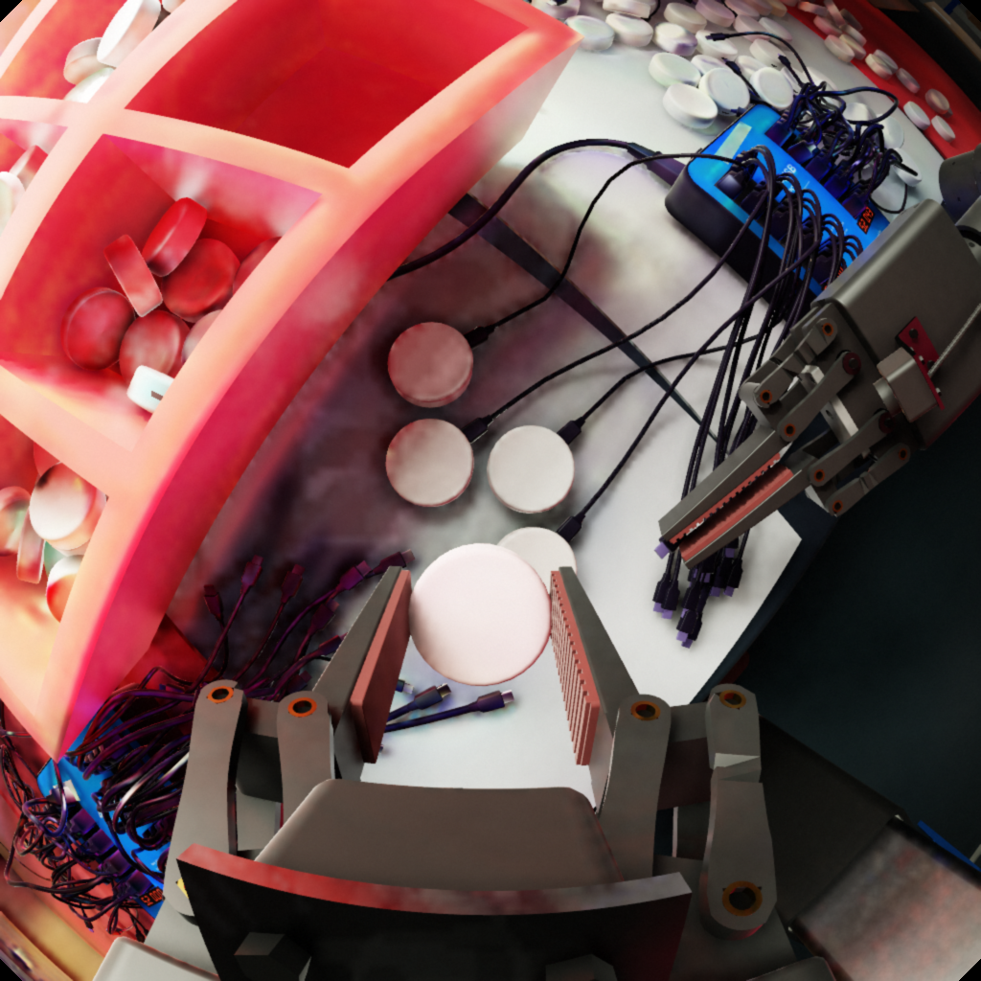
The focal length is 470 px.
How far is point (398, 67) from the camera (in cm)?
20.7
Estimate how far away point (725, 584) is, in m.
0.267
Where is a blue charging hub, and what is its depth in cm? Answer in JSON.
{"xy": [115, 795], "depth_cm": 15.3}
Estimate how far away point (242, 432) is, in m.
0.196
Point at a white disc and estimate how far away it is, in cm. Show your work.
Location: (524, 453)
Opposite edges: (486, 469), (574, 469)
Size in the image = 574 − 486 = 88 px
Real size ≈ 4.9 cm
Depth = focal length × real size ÷ size in the image = 470 × 4.9 ÷ 88 = 26.2 cm
